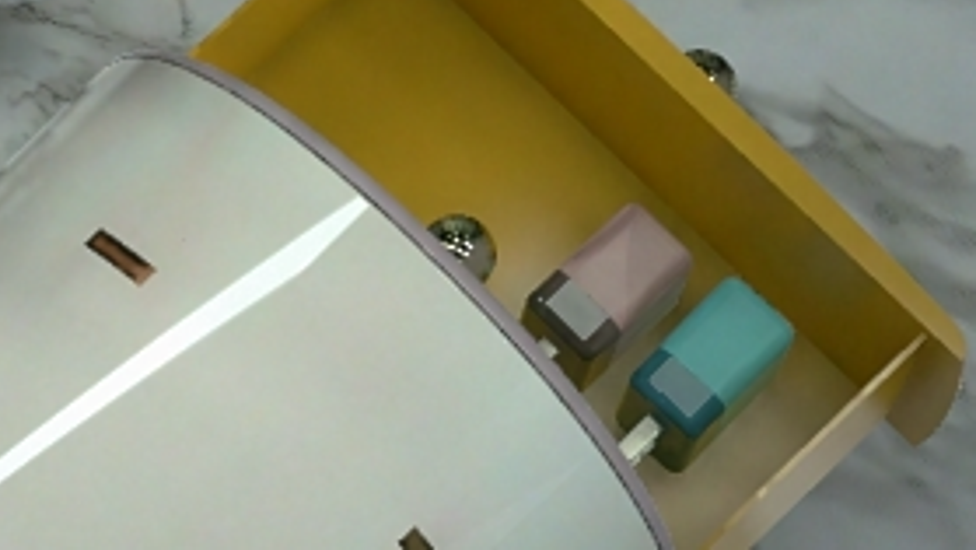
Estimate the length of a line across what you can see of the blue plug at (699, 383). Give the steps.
True size: about 3.1 cm
Opposite edges: (661, 346), (734, 417)
Size in pixels = sqrt((734 - 661)^2 + (417 - 346)^2) = 102 px
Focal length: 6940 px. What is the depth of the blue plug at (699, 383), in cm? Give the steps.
Depth = focal length * true size / size in pixels = 6940 * 3.1 / 102 = 210.9 cm
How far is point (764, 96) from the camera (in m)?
2.162
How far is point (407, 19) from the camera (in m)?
2.060
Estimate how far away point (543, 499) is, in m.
1.859
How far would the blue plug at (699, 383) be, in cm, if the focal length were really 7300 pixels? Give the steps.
Depth = focal length * true size / size in pixels = 7300 * 3.1 / 102 = 221.9 cm
